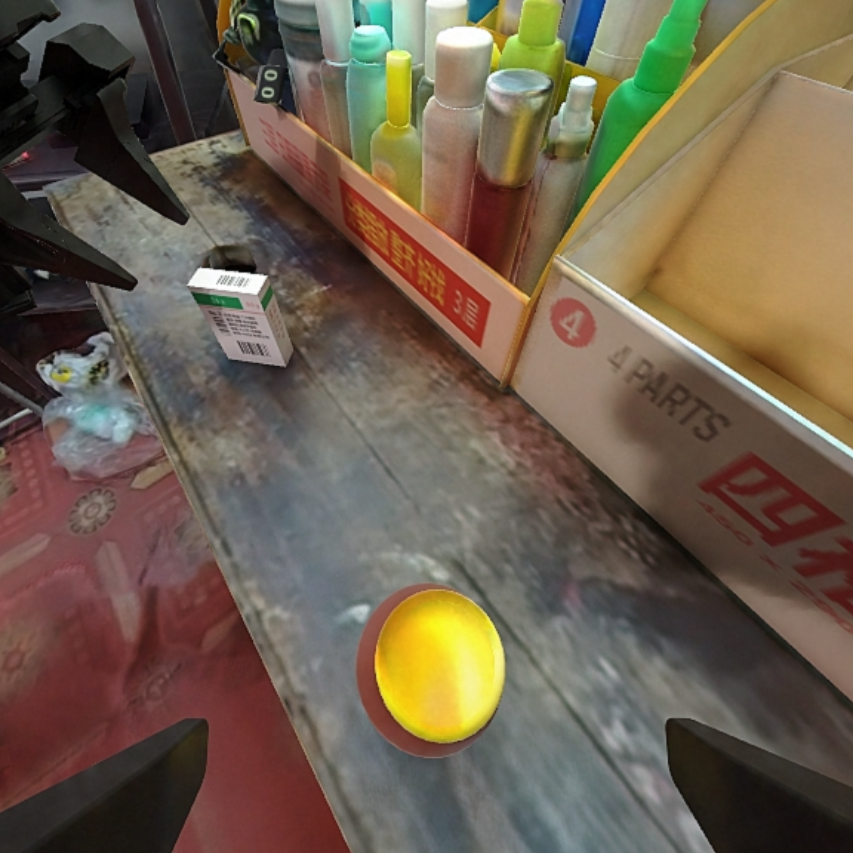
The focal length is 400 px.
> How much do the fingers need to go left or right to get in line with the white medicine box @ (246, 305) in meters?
0.119 to the left
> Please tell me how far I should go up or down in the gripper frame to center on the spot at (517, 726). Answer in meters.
0.083 down
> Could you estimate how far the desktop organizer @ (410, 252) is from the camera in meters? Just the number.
0.342
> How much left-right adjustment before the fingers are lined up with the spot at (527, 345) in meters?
0.081 to the right
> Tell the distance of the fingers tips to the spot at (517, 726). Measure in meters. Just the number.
0.178
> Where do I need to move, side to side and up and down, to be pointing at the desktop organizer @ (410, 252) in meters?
0.001 to the left / 0.233 up
